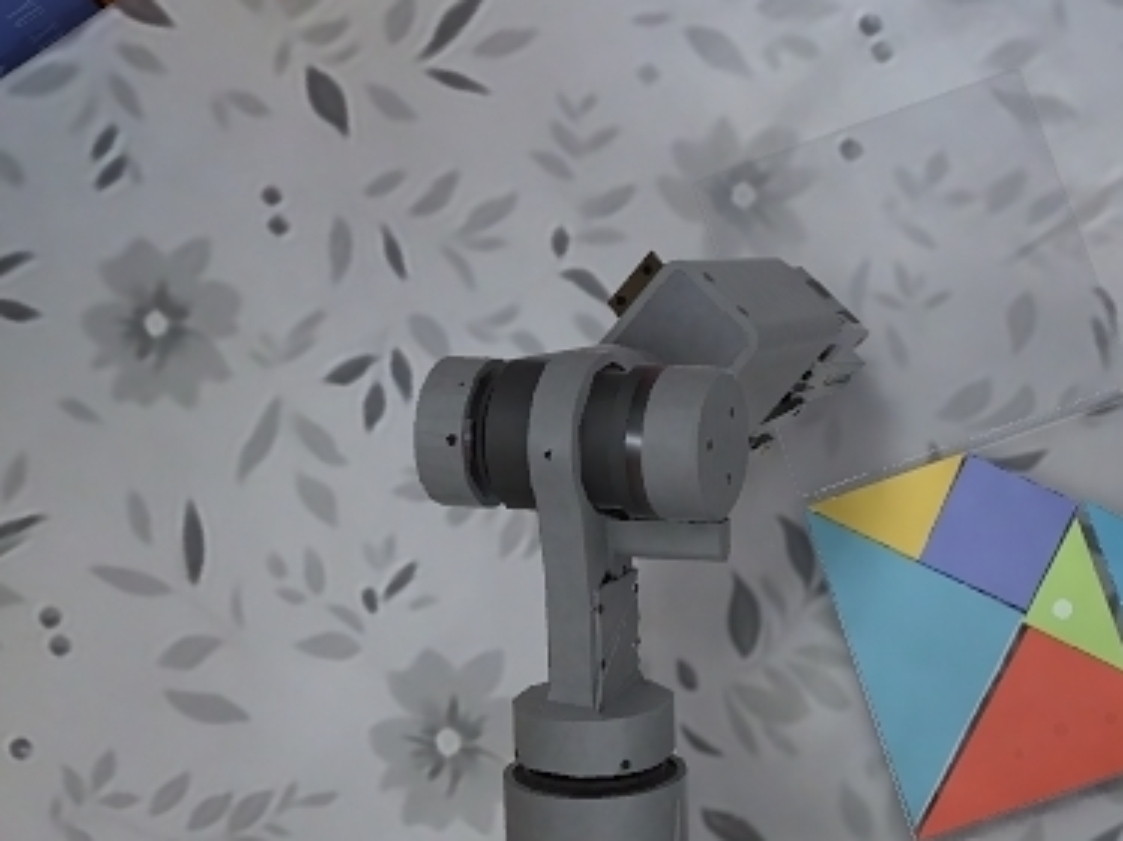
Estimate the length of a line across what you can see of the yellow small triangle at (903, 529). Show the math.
True size ≈ 3.5 cm
Opposite edges: (886, 479), (913, 559)
Apparent size = √((913 - 886)² + (559 - 479)²) = 84 px
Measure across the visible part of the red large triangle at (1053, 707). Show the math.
True size ≈ 6.6 cm
Opposite edges: (1027, 629), (1080, 786)
Apparent size = √((1080 - 1027)² + (786 - 629)²) = 166 px
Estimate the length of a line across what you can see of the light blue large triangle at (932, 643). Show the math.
True size ≈ 6.8 cm
Opposite edges: (859, 669), (1021, 613)
Apparent size = √((1021 - 859)² + (669 - 613)²) = 171 px
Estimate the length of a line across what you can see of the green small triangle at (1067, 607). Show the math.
True size ≈ 3.4 cm
Opposite edges: (1024, 623), (1104, 595)
Apparent size = √((1104 - 1024)² + (623 - 595)²) = 85 px
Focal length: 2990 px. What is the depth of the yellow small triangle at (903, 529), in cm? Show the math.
Distance = focal length · true size / apparent size = 2990 · 3.5 / 84 = 124.6 cm
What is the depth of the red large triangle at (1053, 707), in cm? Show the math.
Distance = focal length · true size / apparent size = 2990 · 6.6 / 166 = 118.9 cm
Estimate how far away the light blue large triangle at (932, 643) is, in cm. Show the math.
Distance = focal length · true size / apparent size = 2990 · 6.8 / 171 = 118.9 cm
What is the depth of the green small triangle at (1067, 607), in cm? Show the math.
Distance = focal length · true size / apparent size = 2990 · 3.4 / 85 = 119.6 cm
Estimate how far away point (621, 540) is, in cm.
89.8
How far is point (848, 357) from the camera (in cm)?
120.6
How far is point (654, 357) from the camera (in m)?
1.02
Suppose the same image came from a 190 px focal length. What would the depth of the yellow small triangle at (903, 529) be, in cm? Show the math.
Distance = focal length · true size / apparent size = 190 · 3.5 / 84 = 7.9 cm
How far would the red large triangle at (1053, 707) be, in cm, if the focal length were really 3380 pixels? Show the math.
Distance = focal length · true size / apparent size = 3380 · 6.6 / 166 = 134.4 cm
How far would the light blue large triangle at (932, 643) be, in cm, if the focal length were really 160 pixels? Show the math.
Distance = focal length · true size / apparent size = 160 · 6.8 / 171 = 6.4 cm
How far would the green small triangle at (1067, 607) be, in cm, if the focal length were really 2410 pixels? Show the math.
Distance = focal length · true size / apparent size = 2410 · 3.4 / 85 = 96.4 cm
